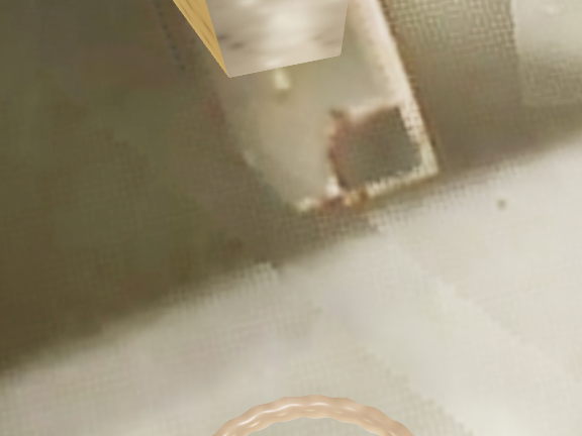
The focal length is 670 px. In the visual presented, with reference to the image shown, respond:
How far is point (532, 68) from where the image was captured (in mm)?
140

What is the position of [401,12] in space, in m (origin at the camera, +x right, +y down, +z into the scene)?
(0.024, -0.044, 0.143)

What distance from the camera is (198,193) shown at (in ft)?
0.451

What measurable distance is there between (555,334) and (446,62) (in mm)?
60

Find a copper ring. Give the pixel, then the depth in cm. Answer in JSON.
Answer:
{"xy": [367, 422], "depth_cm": 12.3}

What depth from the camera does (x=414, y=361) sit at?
0.431ft

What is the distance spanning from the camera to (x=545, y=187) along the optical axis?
0.136 meters

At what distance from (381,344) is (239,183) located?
43mm

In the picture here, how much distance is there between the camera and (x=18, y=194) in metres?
0.138

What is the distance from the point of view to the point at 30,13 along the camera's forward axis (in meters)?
0.144

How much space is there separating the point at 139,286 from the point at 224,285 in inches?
0.66

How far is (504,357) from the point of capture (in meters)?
0.131

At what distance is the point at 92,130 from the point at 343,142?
0.052 m

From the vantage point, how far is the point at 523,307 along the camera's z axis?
0.435 ft

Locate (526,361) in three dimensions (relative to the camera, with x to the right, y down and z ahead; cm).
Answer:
(4.6, 2.8, 13.1)
